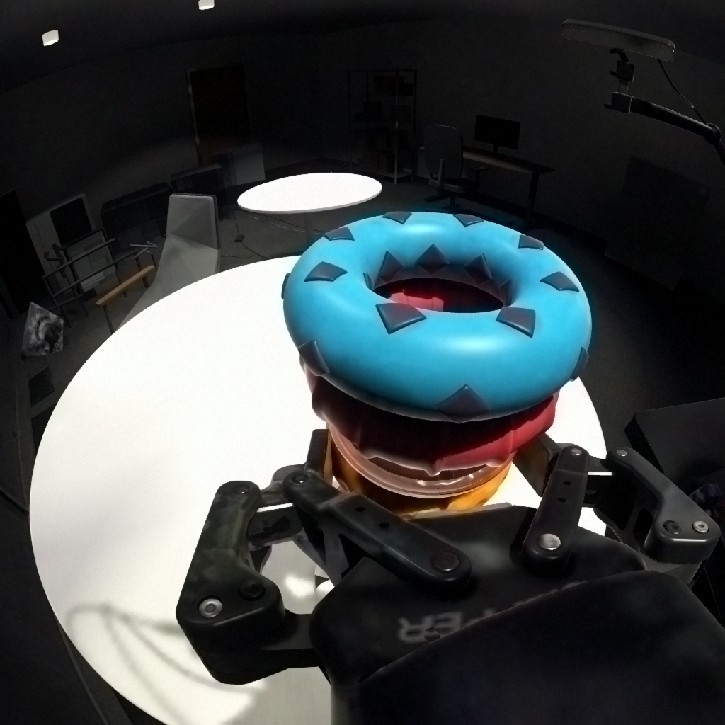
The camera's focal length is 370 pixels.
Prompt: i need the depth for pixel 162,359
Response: ~58cm

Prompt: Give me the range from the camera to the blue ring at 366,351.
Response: ~8cm

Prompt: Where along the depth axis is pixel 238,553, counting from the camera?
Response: ~8cm

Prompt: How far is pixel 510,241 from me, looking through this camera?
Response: ~11cm

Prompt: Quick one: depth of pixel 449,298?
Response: ~14cm

